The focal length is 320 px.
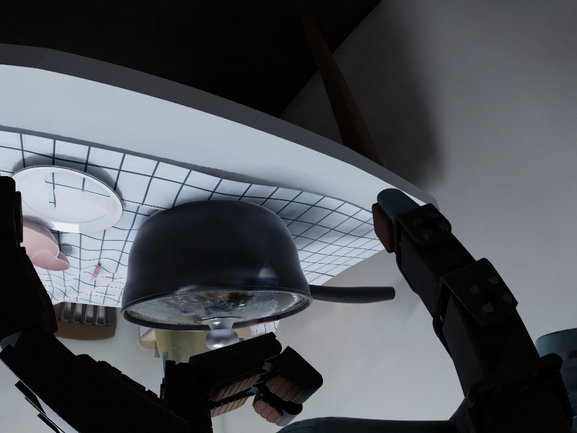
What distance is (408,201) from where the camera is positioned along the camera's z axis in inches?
5.28

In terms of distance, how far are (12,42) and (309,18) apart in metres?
0.981

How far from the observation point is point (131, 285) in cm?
32.9

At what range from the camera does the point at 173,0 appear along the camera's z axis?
732mm

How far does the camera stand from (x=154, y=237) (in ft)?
1.128

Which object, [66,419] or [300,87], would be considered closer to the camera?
[66,419]

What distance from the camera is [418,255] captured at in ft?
0.356

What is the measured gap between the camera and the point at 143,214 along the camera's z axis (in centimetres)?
39.0

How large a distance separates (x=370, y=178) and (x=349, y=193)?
0.133 ft

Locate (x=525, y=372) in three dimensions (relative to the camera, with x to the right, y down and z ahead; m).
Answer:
(0.065, 0.042, 0.063)

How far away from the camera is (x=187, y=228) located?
34.0 cm

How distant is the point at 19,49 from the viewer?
173 mm

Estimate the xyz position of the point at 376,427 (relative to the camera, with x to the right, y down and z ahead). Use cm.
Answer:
(2.4, 5.6, 7.0)

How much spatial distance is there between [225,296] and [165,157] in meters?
0.162

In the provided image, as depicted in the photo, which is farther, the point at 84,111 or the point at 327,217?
the point at 327,217

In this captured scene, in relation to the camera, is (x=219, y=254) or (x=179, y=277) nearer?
(x=179, y=277)

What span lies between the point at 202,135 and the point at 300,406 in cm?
24.8
